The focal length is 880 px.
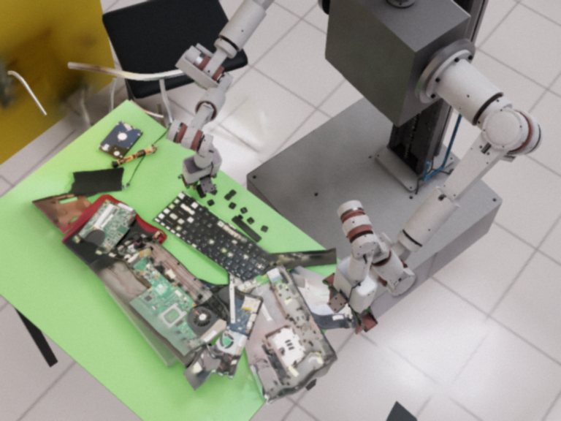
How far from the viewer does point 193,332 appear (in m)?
1.955

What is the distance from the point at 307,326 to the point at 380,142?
0.919 metres

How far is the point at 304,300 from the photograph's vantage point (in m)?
2.062

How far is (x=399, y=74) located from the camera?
1.950 metres

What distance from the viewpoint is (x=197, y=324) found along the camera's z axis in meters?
1.963

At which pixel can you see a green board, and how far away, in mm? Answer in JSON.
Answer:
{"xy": [114, 227], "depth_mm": 2136}

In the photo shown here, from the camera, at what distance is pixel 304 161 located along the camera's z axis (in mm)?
2732

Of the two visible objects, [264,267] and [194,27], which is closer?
[264,267]

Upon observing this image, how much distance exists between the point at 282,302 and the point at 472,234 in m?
0.895

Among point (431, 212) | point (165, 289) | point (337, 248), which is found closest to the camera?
point (431, 212)

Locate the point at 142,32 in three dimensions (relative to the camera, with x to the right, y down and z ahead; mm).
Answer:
(-461, -593, 2941)

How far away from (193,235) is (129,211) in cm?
16.9

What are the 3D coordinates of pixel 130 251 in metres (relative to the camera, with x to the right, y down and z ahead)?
(-0.355, 0.096, 2.086)

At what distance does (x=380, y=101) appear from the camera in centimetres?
208.7

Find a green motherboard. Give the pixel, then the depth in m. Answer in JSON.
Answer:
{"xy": [182, 318], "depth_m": 1.972}

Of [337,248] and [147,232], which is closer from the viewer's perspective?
[147,232]

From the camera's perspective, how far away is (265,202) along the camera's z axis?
2.684 m

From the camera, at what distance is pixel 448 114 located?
254.2 centimetres

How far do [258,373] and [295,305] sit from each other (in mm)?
186

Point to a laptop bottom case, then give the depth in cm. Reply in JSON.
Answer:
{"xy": [275, 368], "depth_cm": 198.2}

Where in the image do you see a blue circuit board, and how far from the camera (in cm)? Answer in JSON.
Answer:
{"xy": [237, 328], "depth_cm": 197.2}
